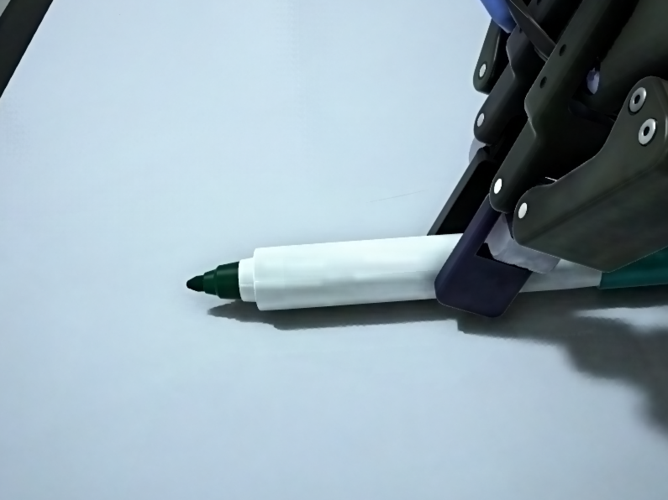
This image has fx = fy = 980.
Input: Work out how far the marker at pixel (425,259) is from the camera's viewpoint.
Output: 28.0 cm
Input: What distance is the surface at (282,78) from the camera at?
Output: 39.9 cm
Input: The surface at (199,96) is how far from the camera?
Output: 39.4 cm
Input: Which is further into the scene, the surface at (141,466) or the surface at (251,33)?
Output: the surface at (251,33)
